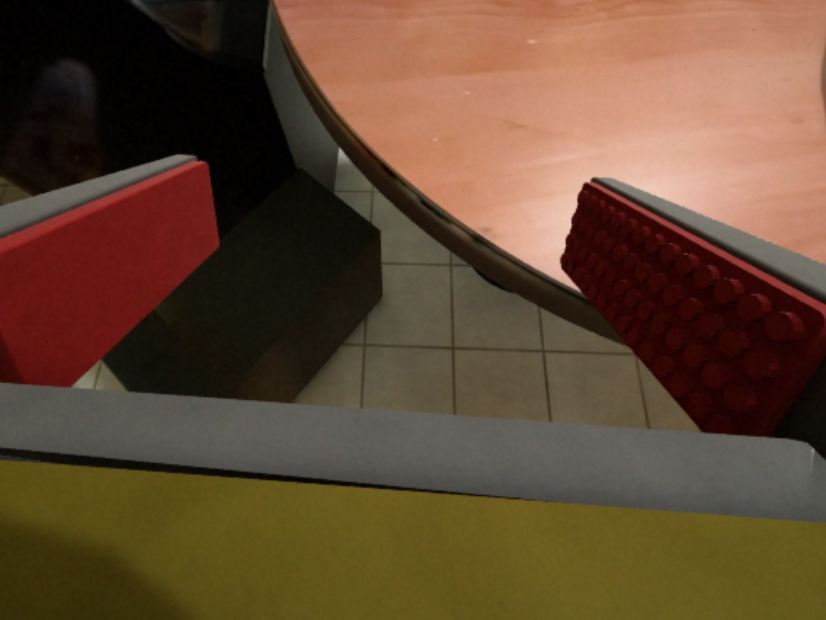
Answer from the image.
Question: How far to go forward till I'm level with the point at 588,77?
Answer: Approximately 0.118 metres

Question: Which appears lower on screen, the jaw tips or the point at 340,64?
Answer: The jaw tips

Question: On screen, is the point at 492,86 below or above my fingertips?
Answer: Above

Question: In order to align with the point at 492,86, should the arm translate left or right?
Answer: Right

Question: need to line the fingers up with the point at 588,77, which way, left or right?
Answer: Right

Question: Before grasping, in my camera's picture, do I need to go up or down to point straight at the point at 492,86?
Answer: Up

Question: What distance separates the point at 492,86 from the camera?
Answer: Approximately 0.194 metres

